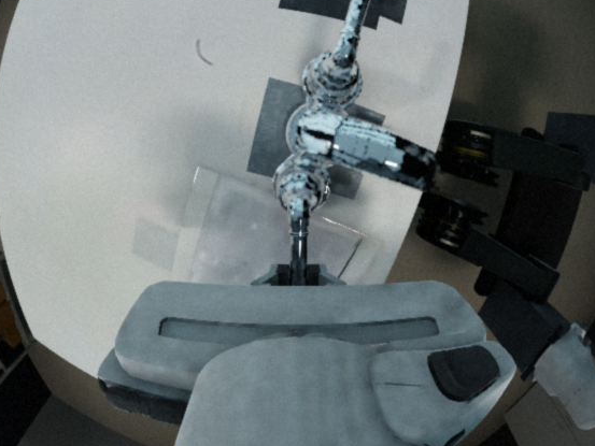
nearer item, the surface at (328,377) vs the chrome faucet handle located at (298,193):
surface at (328,377)
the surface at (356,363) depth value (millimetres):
69
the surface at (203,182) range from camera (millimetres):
255
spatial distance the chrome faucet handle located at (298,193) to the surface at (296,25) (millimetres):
172
